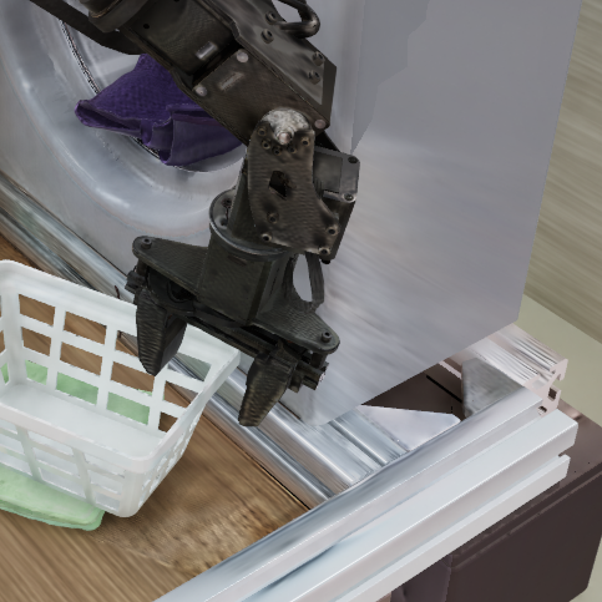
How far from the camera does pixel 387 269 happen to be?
24.96 inches

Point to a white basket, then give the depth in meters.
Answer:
(36, 425), 0.604 meters

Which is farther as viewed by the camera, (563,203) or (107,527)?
(563,203)

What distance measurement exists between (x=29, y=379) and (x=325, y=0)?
0.958 ft

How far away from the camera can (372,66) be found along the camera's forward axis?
552mm

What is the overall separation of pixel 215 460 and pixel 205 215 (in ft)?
0.431

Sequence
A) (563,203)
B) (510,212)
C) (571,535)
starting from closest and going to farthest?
(510,212), (571,535), (563,203)

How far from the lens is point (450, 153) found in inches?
24.46

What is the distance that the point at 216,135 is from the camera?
727 mm

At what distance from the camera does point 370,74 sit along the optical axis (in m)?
0.554

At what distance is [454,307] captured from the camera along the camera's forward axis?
693 millimetres

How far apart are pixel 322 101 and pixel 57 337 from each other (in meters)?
0.271

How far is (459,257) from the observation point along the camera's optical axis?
2.204 feet

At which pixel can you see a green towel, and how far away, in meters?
(49, 502), 0.654 meters

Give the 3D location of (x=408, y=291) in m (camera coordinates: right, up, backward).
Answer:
(0.054, 0.005, -0.656)

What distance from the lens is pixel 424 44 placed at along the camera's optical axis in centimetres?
56.8

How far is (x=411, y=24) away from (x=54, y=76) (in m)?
0.303

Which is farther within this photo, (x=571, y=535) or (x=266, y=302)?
(x=571, y=535)

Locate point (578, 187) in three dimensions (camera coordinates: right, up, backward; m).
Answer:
(0.205, 0.084, -0.974)
